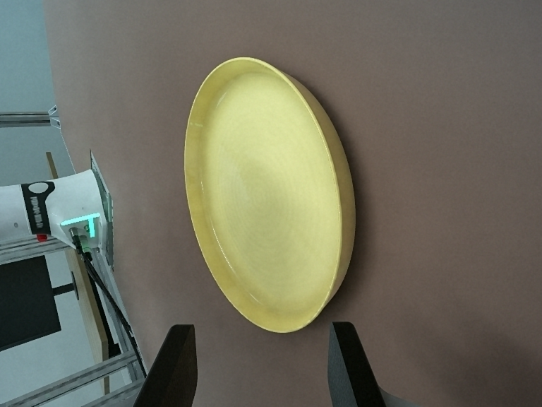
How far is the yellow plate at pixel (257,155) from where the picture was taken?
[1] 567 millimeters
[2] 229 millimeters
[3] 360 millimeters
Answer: [2]
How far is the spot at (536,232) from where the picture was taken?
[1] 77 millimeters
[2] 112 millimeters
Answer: [2]
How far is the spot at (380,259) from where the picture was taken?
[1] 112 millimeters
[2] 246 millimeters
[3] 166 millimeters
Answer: [3]
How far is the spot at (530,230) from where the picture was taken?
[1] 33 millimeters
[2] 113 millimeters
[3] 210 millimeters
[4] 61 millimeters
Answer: [2]
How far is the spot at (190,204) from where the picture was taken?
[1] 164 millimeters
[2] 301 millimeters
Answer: [2]
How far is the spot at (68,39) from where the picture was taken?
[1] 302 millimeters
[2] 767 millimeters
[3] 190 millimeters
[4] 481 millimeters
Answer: [2]
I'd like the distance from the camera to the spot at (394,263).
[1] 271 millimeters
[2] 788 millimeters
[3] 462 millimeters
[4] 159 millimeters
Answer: [4]
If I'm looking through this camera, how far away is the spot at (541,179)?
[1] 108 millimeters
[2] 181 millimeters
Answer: [1]
